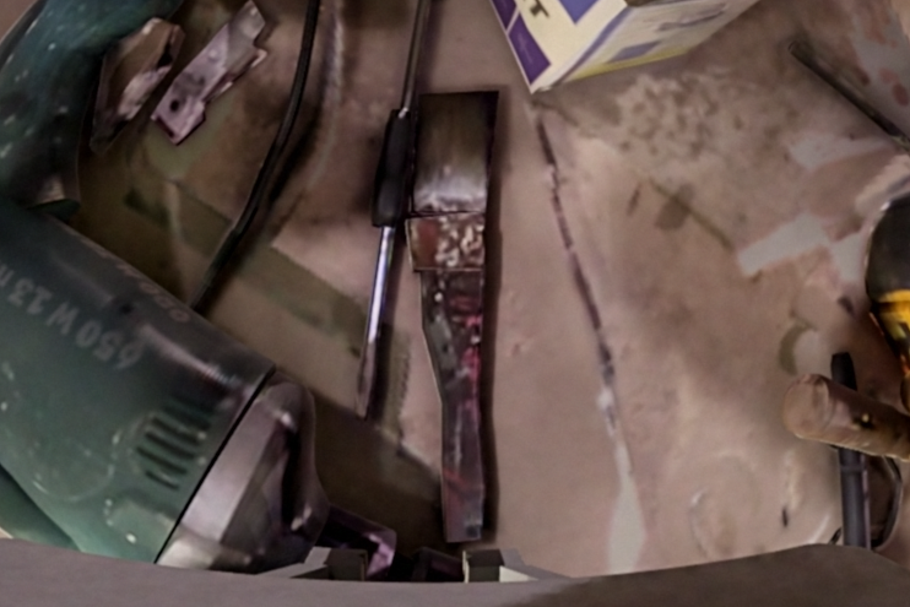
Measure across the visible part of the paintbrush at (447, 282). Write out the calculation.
Physical size ≈ 18.9 cm
Opposite edges: (441, 500), (454, 92)
Size in the image = sqrt((454 - 441)^2 + (500 - 92)^2) = 408 px
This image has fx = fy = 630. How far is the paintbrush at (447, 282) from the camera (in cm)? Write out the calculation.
Depth = focal length * physical size / size in the image = 630 * 18.9 / 408 = 29.2 cm
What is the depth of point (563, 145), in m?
0.296
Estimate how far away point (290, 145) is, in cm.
28.3
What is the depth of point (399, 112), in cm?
27.9
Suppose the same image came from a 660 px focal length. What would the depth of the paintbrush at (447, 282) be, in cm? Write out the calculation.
Depth = focal length * physical size / size in the image = 660 * 18.9 / 408 = 30.6 cm
